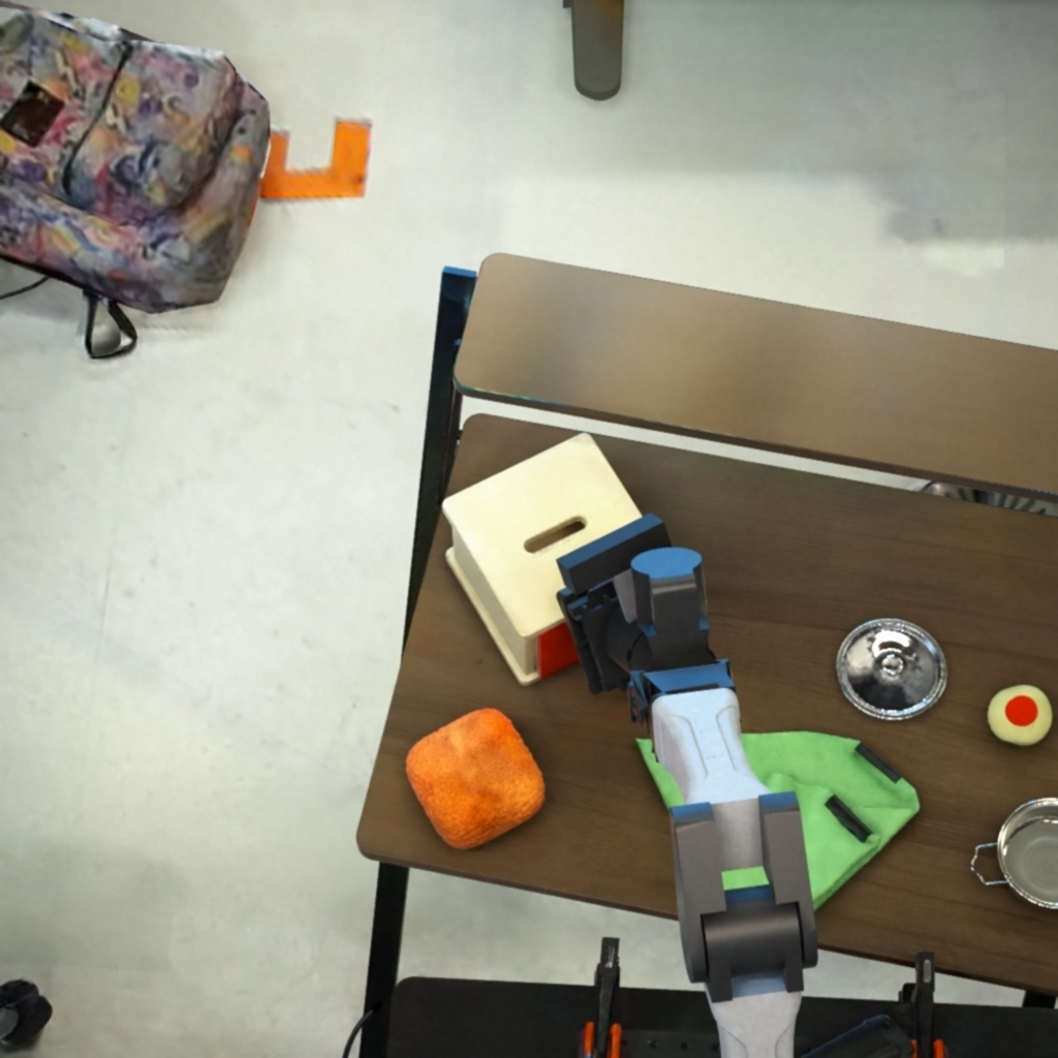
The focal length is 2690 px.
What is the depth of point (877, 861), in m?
2.311
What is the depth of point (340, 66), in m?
3.607
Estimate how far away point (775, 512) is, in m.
2.469
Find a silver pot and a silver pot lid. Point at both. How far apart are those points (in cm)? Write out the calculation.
Silver pot: pixel (1029, 856), depth ≈ 231.1 cm
Silver pot lid: pixel (888, 652), depth ≈ 239.8 cm
Difference in the image plane ≈ 20.3 cm
Depth difference = 239.8 - 231.1 = 8.7 cm
Distance = √(difference in the image plane² + depth difference²) = √(20.3² + 8.7²) = 22.1 cm
